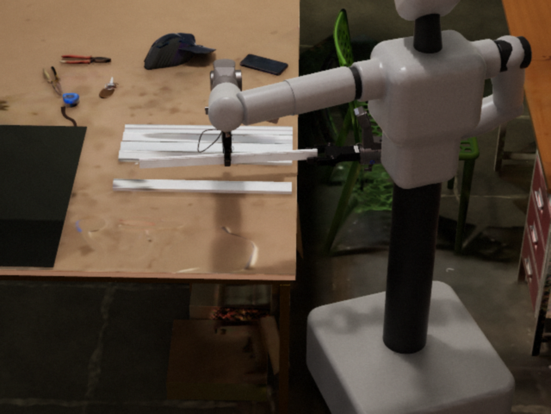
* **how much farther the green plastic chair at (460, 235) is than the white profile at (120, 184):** 0.91 meters
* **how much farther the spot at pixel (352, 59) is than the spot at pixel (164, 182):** 0.92 meters
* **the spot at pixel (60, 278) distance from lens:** 3.36 meters
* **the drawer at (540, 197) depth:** 4.00 meters
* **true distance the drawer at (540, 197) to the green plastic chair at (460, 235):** 0.54 meters
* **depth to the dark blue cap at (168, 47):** 4.09 meters
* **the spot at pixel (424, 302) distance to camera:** 3.67 meters
